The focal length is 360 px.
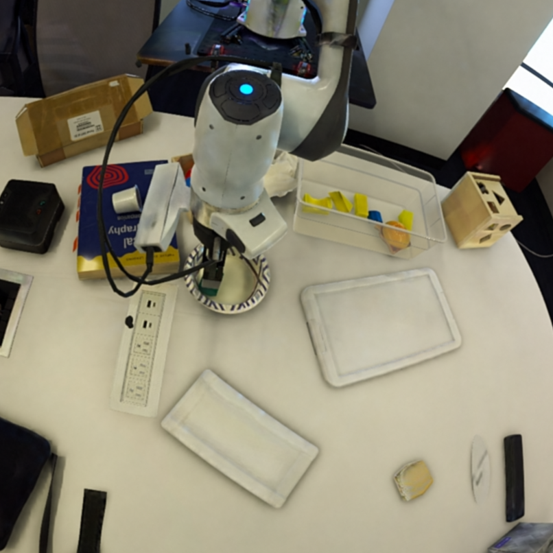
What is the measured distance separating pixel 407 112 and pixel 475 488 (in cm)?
191.8

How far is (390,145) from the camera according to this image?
6.778 feet

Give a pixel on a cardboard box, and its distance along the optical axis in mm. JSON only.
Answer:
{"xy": [98, 101], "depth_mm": 658}

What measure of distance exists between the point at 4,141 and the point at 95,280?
1.631 ft

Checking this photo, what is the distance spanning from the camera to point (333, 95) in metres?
0.364

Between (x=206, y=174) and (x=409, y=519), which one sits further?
(x=409, y=519)

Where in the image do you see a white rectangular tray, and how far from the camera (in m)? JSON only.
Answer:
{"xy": [223, 444], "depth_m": 0.500}

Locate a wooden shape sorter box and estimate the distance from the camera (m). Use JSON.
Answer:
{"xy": [466, 213], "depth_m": 0.787}

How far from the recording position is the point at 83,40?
2.680ft

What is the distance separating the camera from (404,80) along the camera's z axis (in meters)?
1.641

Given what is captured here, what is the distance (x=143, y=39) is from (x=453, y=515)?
1.401 m

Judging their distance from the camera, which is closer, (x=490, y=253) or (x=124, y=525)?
(x=124, y=525)

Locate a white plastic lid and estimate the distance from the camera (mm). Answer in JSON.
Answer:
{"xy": [361, 321], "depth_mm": 668}

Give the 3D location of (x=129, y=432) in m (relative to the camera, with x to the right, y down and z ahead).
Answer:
(-0.229, 0.247, 0.489)

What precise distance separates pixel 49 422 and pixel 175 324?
0.917ft

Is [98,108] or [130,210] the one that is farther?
[98,108]

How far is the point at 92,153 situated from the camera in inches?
27.68

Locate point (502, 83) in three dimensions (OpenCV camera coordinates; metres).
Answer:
(1.290, -1.075, 1.517)

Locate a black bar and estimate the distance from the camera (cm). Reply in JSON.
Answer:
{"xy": [514, 449], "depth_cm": 59.3}

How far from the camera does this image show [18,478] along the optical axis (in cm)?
36.4

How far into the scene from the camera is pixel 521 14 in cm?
112.6

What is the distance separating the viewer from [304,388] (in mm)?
590
